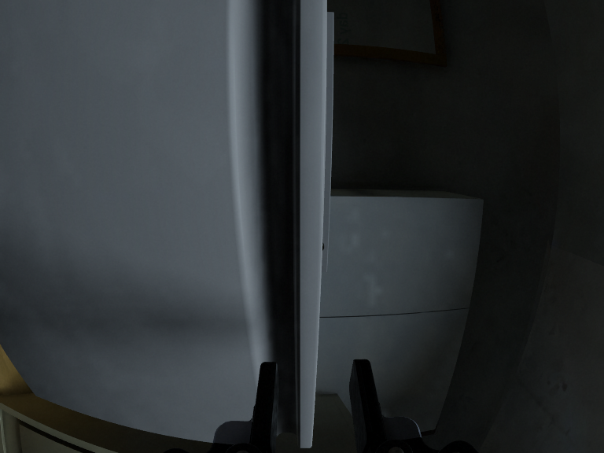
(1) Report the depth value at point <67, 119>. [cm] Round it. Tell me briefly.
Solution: Somewhere near 11 centimeters.
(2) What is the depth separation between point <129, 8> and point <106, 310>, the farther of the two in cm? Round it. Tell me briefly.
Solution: Roughly 6 centimeters farther from the camera.
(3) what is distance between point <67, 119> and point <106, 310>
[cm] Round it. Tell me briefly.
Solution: 11 centimeters
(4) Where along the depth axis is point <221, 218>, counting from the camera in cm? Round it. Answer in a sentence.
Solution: The camera is 13 centimeters from point <221, 218>.
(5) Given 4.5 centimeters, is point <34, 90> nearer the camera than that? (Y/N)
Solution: N.
